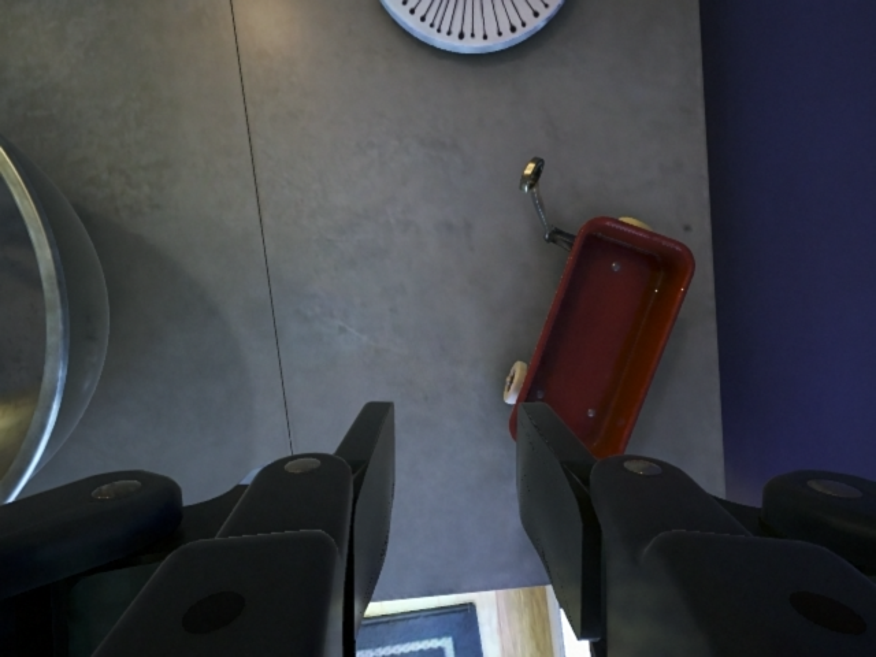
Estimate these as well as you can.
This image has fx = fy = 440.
Calculate the tool-frame translation, excluding approach, that aligns the gripper with the red toy wagon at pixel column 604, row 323.
It needs 6.9 cm to the right and 2.1 cm up.
The gripper must shift which way to line up with the spot at pixel column 616, row 205, left or right?
That's right.
The spot at pixel column 742, row 242 is the target. How far do I shift sideways and vertically to align?
That's 15.9 cm to the right and 6.1 cm up.
does the spot at pixel column 342, row 214 fall within 8 cm of gripper tips
No
Report the distance the red toy wagon lies ahead of the fingertips along the gripper's heading.
The red toy wagon is 9.6 cm ahead.
Along the approach direction, how far must the gripper still advance to reach the spot at pixel column 616, row 205?
Looks like 12.3 cm.
camera view, up or down, to get the fingers pointed at the spot at pixel column 616, row 205
It has to go up to point at the spot at pixel column 616, row 205.
